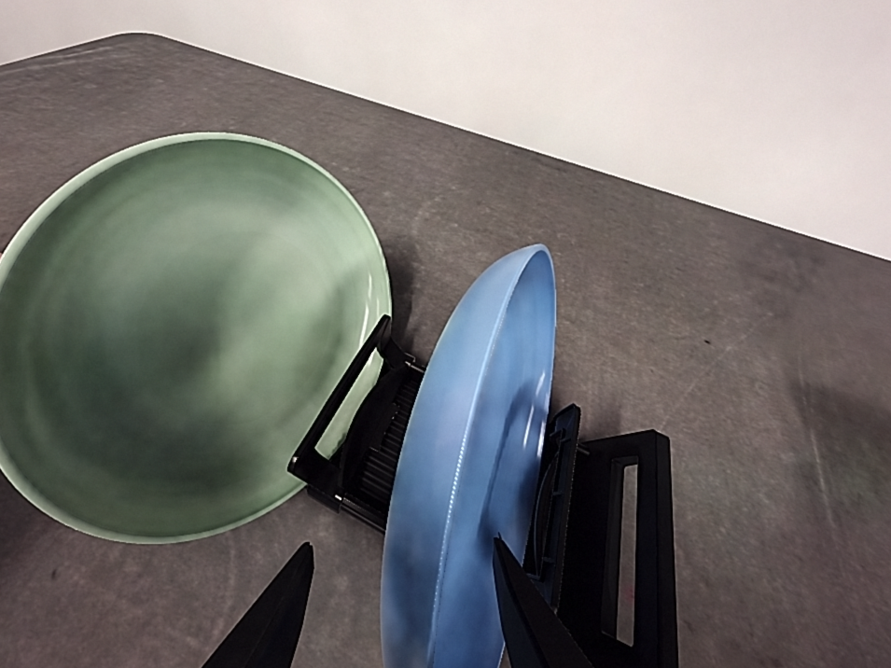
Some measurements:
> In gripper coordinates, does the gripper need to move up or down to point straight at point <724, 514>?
down
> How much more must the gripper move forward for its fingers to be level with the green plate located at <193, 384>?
approximately 6.4 centimetres
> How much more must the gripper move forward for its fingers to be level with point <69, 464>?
approximately 2.1 centimetres
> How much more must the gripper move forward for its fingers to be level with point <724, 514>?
approximately 11.8 centimetres
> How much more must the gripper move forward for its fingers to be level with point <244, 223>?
approximately 9.8 centimetres
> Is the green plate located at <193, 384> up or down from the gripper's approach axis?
up
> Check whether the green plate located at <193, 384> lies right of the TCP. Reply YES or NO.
NO
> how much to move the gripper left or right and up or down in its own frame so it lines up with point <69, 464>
left: 12.5 centimetres, then up: 1.6 centimetres
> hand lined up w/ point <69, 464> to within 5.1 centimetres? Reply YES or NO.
NO
